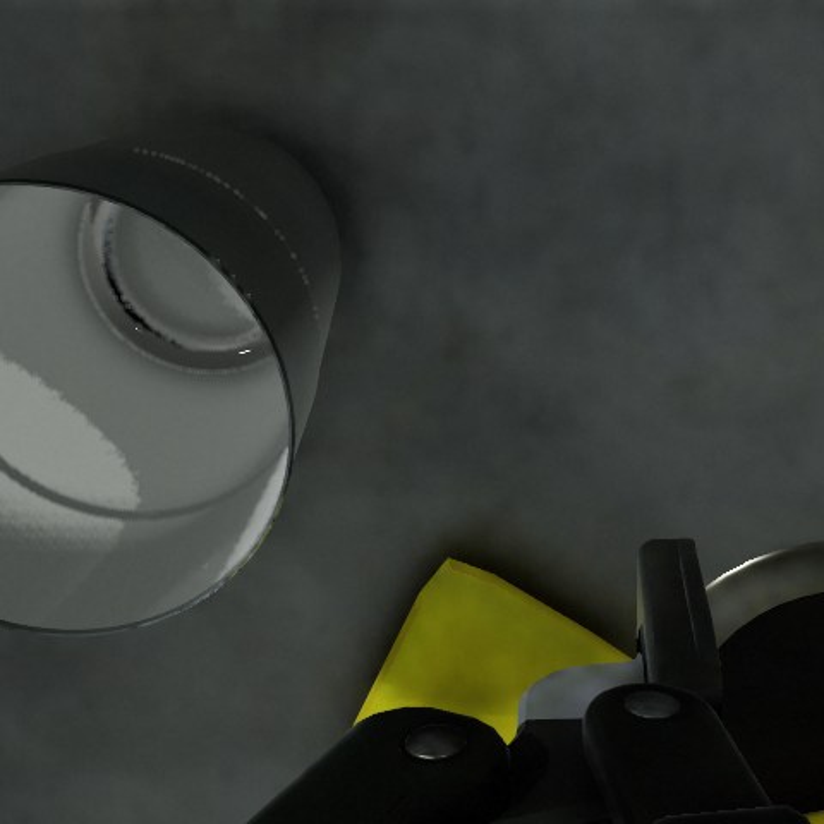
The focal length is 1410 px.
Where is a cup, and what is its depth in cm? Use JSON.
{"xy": [208, 296], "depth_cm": 29.0}
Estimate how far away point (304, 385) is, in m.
0.210
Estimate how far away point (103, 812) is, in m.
0.333
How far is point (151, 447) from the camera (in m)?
0.263
